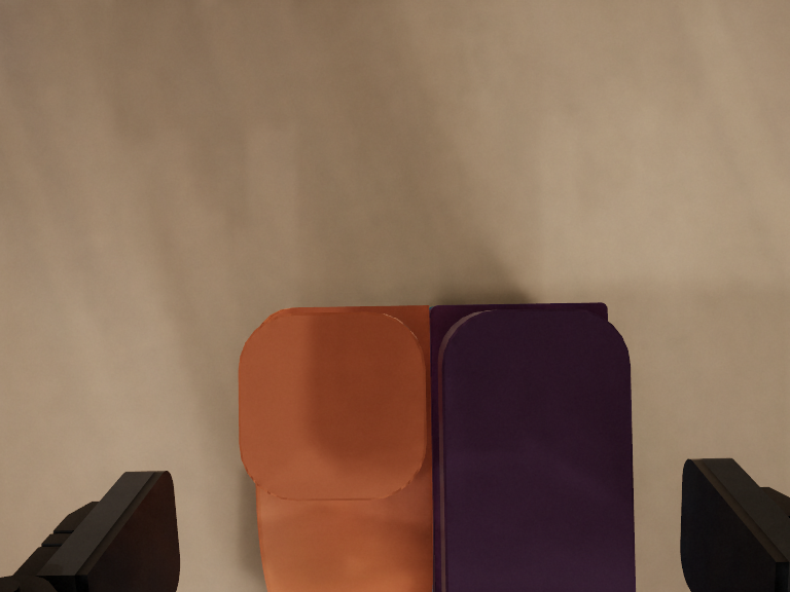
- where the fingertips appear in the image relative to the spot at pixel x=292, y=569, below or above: Above.
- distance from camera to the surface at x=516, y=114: 23 cm.
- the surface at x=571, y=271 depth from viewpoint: 23 cm.
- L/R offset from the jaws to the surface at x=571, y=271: 4 cm to the right.
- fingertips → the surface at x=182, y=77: 14 cm.
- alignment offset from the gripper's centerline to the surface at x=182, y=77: 7 cm to the left, then 8 cm up.
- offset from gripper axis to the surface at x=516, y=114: 2 cm to the right, then 7 cm up.
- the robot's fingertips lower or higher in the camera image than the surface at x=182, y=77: Lower.
